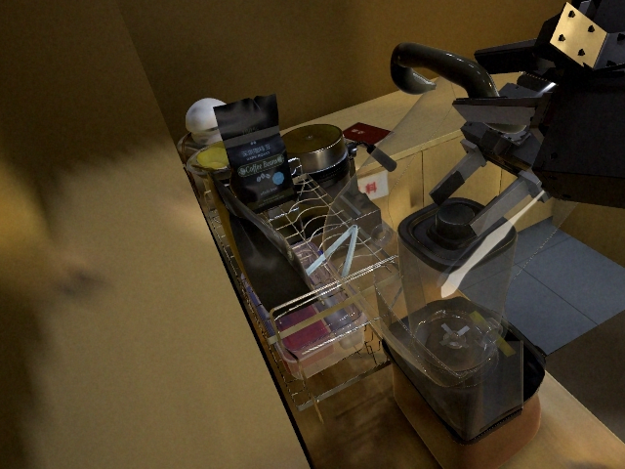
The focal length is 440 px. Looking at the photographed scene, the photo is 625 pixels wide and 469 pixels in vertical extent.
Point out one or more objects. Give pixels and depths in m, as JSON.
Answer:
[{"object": "clear storage box", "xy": [346, 345], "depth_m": 0.760}, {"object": "black coffee bag", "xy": [260, 139], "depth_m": 0.862}]

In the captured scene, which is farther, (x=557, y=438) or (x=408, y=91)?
(x=557, y=438)

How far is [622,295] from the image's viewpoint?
1748 mm

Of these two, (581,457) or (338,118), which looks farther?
(338,118)

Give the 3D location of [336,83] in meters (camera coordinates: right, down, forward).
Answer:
(0.106, -0.666, 1.916)

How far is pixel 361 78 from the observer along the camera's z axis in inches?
76.87

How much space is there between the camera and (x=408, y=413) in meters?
0.77

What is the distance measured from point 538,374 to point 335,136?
27.63 inches

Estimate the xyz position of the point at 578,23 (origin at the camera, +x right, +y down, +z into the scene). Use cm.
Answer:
(15.6, -12.4, 25.1)

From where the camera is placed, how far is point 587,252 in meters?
1.97

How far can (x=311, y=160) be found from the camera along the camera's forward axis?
3.440 ft

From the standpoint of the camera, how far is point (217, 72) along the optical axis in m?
1.70

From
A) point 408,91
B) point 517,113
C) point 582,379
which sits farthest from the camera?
point 582,379

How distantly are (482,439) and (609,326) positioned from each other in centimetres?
92.9

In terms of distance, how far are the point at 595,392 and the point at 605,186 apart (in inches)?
45.55

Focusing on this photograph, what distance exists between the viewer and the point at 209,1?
5.142ft

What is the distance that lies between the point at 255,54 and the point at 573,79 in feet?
5.34

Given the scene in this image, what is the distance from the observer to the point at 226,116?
2.676ft
